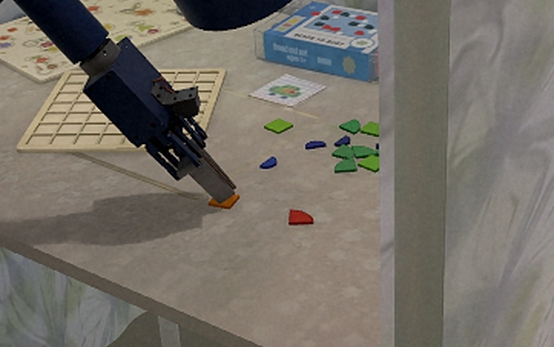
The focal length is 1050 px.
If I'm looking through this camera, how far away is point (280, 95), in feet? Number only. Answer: 4.4
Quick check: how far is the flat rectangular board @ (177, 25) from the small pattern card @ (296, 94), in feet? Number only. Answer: 1.0
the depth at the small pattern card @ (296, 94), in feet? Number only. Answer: 4.4
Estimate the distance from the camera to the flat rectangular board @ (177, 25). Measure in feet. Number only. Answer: 5.1
